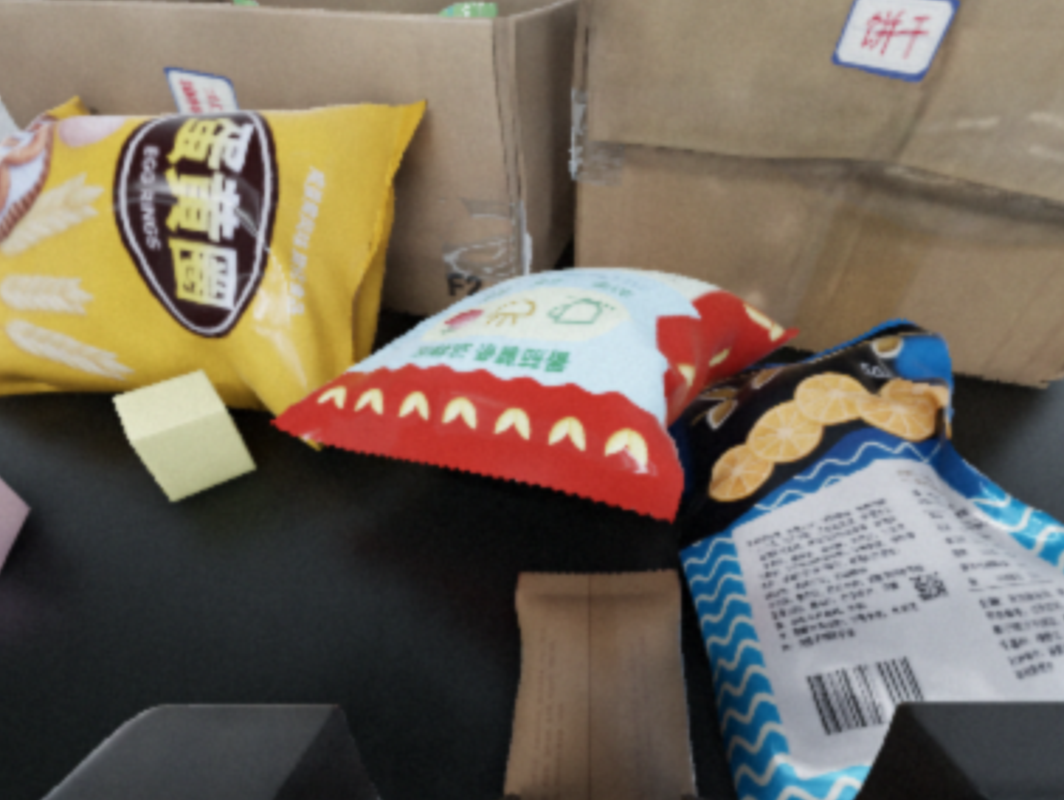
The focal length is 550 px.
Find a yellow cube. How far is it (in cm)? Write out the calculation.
Location: (190, 429)
Edges: (163, 381), (205, 487)
Size in pixels = sqrt((205 - 163)^2 + (487 - 381)^2) = 114 px
Real size: about 4.7 cm
Depth = focal length * real size / size in pixels = 550 * 4.7 / 114 = 22.7 cm
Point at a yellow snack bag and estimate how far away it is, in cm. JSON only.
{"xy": [77, 280], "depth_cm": 22.7}
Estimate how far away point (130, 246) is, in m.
0.224
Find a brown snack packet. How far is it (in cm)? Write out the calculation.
Location: (600, 666)
Edges: (517, 687), (684, 687)
Size in pixels = 684 - 517 = 167 px
Real size: about 5.0 cm
Depth = focal length * real size / size in pixels = 550 * 5.0 / 167 = 16.5 cm
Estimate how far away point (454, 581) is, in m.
0.208
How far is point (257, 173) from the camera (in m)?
0.220
